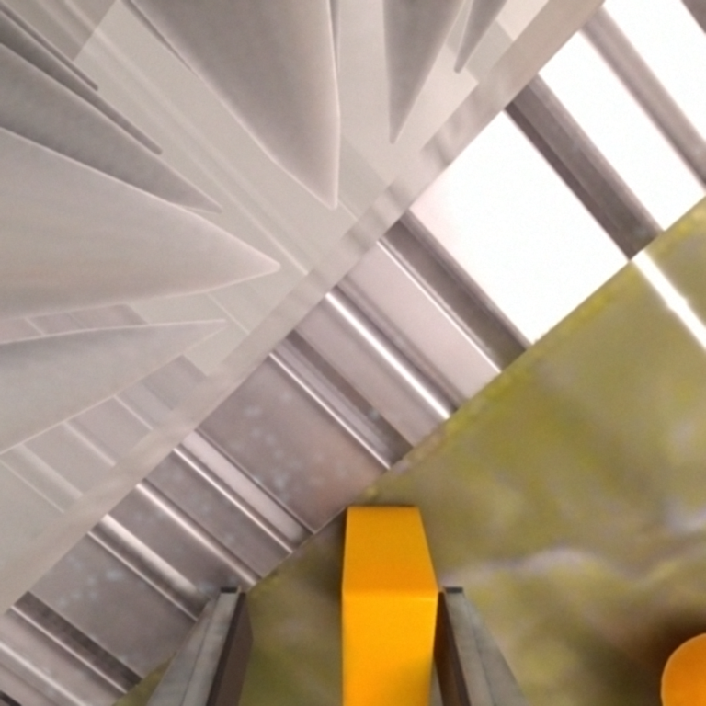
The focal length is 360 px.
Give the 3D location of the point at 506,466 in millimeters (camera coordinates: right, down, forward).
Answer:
(42, 31, 100)

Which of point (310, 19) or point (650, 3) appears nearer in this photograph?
point (310, 19)

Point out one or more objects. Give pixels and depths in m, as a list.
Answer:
- yellow toy block (403,631): 0.074 m

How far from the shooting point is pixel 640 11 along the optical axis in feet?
0.26

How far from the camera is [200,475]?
0.10 m

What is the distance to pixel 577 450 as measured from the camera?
3.89 inches

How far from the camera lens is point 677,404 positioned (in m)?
0.10

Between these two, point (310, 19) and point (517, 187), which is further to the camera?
point (517, 187)

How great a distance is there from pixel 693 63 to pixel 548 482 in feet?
0.34

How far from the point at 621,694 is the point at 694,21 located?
7.25 inches

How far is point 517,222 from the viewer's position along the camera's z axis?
8.8 centimetres

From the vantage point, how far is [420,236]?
10.0 centimetres

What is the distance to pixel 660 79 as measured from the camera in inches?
3.20

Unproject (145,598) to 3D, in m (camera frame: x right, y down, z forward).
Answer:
(-0.065, 0.077, 0.113)

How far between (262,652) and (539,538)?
9.3 cm

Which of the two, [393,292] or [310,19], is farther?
[393,292]

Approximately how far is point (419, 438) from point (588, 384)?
0.05m

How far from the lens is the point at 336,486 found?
104 mm
